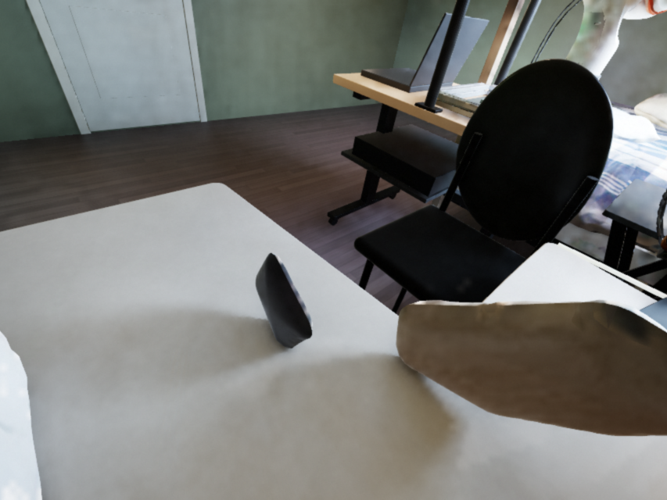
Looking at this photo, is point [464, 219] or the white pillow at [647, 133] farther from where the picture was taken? Point [464, 219]
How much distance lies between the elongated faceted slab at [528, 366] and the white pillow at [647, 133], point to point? 1769 mm
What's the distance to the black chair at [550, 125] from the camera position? 657 mm
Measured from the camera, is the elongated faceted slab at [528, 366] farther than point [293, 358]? Nope
